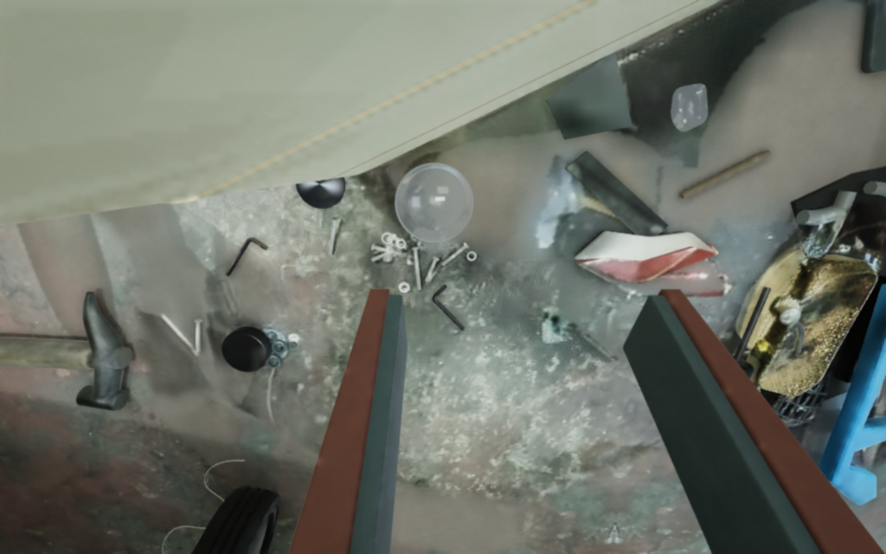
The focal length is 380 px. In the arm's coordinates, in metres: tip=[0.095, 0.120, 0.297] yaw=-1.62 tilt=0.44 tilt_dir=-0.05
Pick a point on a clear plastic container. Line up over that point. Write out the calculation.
Clear plastic container: pixel (436, 197)
Going straight down, the gripper lands at: (462, 200)
Gap right in the image ≈ -0.024 m
Gap up in the image ≈ 0.004 m
Image right, in the arm's axes = (cos(yaw), sin(yaw)) = (cos(-1.62), sin(-1.62)) = (-0.049, -0.999)
Image up, in the arm's axes = (-sin(yaw), cos(yaw)) = (0.999, -0.049)
Move = gap right · image right + gap up · image up = -0.024 · (-0.049, -0.999) + 0.004 · (0.999, -0.049) = (0.005, 0.024) m
Target = tip + move = (0.095, 0.120) + (0.005, 0.024) = (0.100, 0.144) m
Length of the move = √(0.005² + 0.024²) = 0.025 m
Lined up before moving (within 0.02 m)? 0.025 ≥ 0.02, so no
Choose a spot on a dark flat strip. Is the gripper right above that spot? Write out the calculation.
Dark flat strip: pixel (627, 200)
Going straight down, the gripper lands at: (462, 200)
Gap right in the image ≈ 0.158 m
Gap up in the image ≈ 0.001 m
Image right, in the arm's axes = (cos(yaw), sin(yaw)) = (cos(-1.62), sin(-1.62)) = (-0.049, -0.999)
Image up, in the arm's axes = (-sin(yaw), cos(yaw)) = (0.999, -0.049)
Move = gap right · image right + gap up · image up = 0.158 · (-0.049, -0.999) + 0.001 · (0.999, -0.049) = (-0.007, -0.158) m
Target = tip + move = (0.095, 0.120) + (-0.007, -0.158) = (0.088, -0.038) m
Length of the move = √((-0.007)² + (-0.158)²) = 0.158 m
Lined up (within 0.02 m)? 0.158 ≥ 0.02, so no
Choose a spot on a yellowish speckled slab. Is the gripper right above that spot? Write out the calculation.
Yellowish speckled slab: pixel (792, 348)
Going straight down, the gripper lands at: (462, 200)
Gap right in the image ≈ 0.324 m
Gap up in the image ≈ -0.140 m
Image right, in the arm's axes = (cos(yaw), sin(yaw)) = (cos(-1.62), sin(-1.62)) = (-0.049, -0.999)
Image up, in the arm's axes = (-sin(yaw), cos(yaw)) = (0.999, -0.049)
Move = gap right · image right + gap up · image up = 0.324 · (-0.049, -0.999) + (-0.140) · (0.999, -0.049) = (-0.156, -0.317) m
Target = tip + move = (0.095, 0.120) + (-0.156, -0.317) = (-0.061, -0.197) m
Length of the move = √((-0.156)² + (-0.317)²) = 0.353 m
Lined up (within 0.02 m)? 0.353 ≥ 0.02, so no
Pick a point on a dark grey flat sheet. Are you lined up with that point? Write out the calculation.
Dark grey flat sheet: pixel (606, 106)
Going straight down, the gripper lands at: (462, 200)
Gap right in the image ≈ 0.129 m
Gap up in the image ≈ 0.083 m
Image right, in the arm's axes = (cos(yaw), sin(yaw)) = (cos(-1.62), sin(-1.62)) = (-0.049, -0.999)
Image up, in the arm's axes = (-sin(yaw), cos(yaw)) = (0.999, -0.049)
Move = gap right · image right + gap up · image up = 0.129 · (-0.049, -0.999) + 0.083 · (0.999, -0.049) = (0.077, -0.133) m
Target = tip + move = (0.095, 0.120) + (0.077, -0.133) = (0.172, -0.013) m
Length of the move = √(0.077² + (-0.133)²) = 0.154 m
Lined up (within 0.02 m)? 0.154 ≥ 0.02, so no
